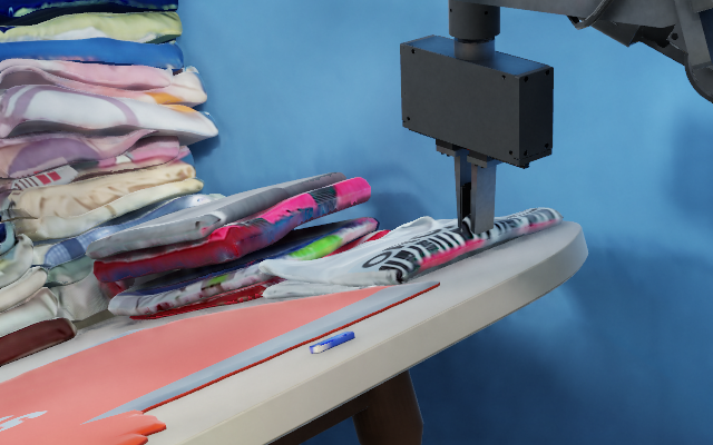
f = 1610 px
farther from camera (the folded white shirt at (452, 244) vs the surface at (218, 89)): The surface at (218, 89).
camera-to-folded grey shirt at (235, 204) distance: 1.70 m.
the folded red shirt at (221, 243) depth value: 1.66 m.
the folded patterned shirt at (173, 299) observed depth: 1.72 m.
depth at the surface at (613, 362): 1.76 m.
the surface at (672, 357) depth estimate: 1.71 m.
